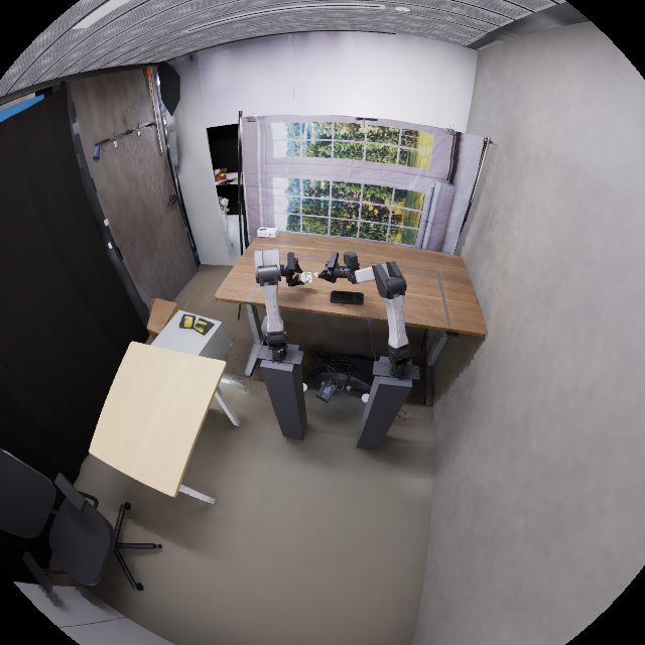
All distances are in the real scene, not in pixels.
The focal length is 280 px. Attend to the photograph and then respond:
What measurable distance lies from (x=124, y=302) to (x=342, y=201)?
193.6cm

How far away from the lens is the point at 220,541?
1248 millimetres

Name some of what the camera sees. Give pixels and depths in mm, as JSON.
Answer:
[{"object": "black phone", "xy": [345, 297], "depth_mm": 1413}]

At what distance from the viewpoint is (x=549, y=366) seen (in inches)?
28.96

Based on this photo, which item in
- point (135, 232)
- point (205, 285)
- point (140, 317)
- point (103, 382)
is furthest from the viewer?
point (205, 285)

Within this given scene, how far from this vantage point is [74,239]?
4.299ft

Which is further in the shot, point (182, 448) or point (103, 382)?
point (103, 382)

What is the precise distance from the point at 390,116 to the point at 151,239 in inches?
93.53

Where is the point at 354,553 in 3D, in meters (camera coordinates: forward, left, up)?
(1.233, -0.187, -1.360)

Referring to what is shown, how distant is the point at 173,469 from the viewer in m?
1.026

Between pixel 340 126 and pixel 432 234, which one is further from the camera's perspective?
pixel 432 234

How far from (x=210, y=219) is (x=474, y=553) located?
3422 millimetres

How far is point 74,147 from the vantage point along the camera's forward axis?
1056mm

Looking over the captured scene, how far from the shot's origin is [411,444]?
5.650ft

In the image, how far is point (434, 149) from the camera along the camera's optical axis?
4.357 ft

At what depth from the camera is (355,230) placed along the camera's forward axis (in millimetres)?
1816

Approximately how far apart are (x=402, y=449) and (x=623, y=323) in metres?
1.565

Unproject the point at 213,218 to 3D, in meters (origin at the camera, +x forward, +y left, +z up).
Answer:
(2.688, 1.174, 1.120)
